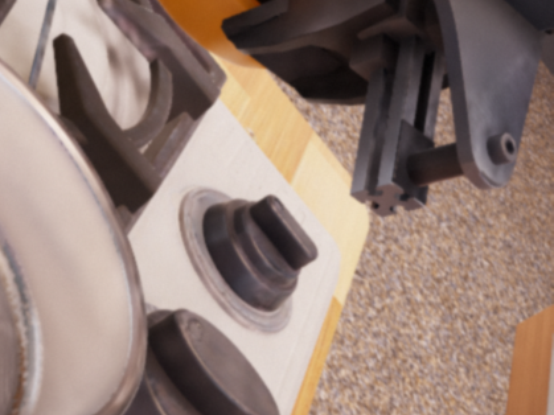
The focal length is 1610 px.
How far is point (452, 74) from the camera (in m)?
0.276
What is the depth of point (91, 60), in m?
0.463
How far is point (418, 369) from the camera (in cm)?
188.0
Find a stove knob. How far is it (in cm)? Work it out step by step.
Pixel: (261, 253)
Edges: (221, 202), (293, 291)
Size in the image = √((293 − 221)² + (291 − 202)²) = 114 px
True size ≈ 3.3 cm
Distance = focal length × true size / size in the image = 1610 × 3.3 / 114 = 46.6 cm
